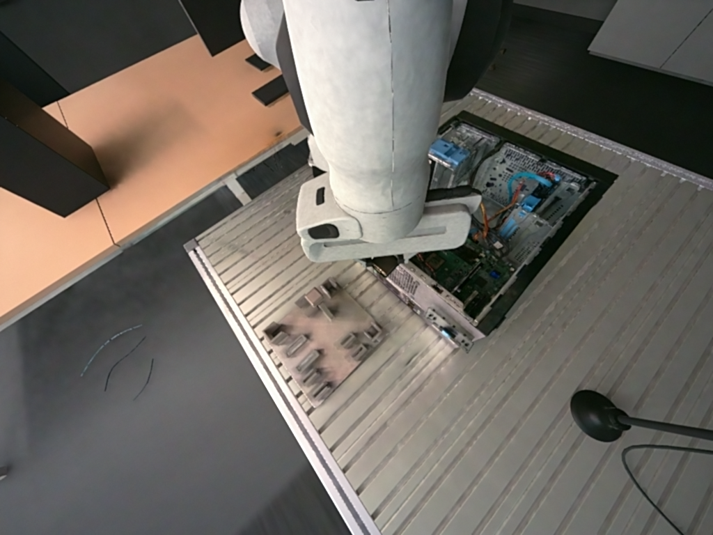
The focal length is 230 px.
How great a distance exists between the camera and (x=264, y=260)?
2.136ft

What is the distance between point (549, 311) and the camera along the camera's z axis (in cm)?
52.1

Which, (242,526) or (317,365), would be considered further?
(242,526)

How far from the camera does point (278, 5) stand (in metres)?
0.415

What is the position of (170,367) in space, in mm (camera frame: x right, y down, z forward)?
(-1103, 594, 1347)

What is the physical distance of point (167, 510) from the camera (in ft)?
3.474

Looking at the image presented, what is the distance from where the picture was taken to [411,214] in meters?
0.198

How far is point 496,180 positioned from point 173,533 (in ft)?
6.261

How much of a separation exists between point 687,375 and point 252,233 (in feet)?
3.404

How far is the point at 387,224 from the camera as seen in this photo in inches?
7.76

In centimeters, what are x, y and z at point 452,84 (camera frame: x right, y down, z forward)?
(8.0, -15.3, 19.0)

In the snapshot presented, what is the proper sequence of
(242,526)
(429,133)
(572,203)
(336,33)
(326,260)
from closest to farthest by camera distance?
(336,33) → (429,133) → (326,260) → (572,203) → (242,526)

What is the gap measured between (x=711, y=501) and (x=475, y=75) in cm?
72.9

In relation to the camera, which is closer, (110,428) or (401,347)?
(401,347)

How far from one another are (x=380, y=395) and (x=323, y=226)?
1.348ft

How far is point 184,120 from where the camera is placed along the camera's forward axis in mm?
1117

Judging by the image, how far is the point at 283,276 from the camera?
0.621 metres
